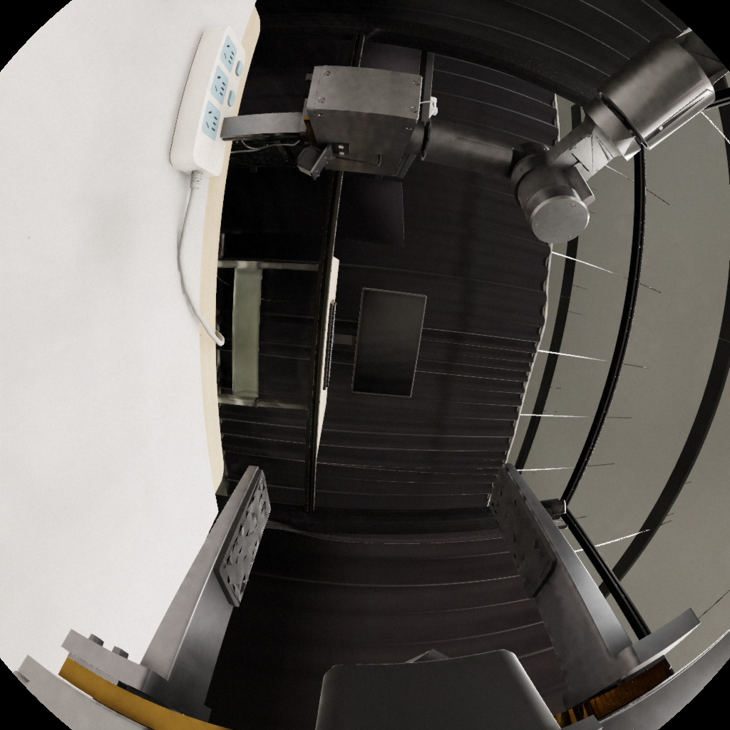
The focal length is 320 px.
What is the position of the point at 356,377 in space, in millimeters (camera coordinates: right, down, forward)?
(-46, 64, 1651)

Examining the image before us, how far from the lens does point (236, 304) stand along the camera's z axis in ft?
4.874

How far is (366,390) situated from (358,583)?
0.983 metres

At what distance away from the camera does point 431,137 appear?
0.787 feet

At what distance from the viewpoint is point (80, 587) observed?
0.411ft

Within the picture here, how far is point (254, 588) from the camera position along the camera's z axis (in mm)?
1148

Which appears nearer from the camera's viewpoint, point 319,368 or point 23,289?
point 23,289

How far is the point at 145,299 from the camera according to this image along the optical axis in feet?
0.753

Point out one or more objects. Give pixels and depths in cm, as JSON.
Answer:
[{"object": "grey power cord", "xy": [185, 279], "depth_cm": 28.8}, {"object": "white power strip", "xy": [226, 66], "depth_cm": 19.8}]

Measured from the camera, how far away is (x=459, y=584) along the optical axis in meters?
1.266

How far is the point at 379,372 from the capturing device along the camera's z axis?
5.408 ft

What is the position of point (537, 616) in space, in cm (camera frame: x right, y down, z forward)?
(84.3, 123.0, 108.0)

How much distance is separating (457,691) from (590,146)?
338 mm

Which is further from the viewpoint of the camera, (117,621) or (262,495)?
(117,621)

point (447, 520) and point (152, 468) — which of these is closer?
point (152, 468)

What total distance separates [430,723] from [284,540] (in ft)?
5.555

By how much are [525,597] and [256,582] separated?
132.1 centimetres

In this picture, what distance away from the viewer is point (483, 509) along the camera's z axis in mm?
1309
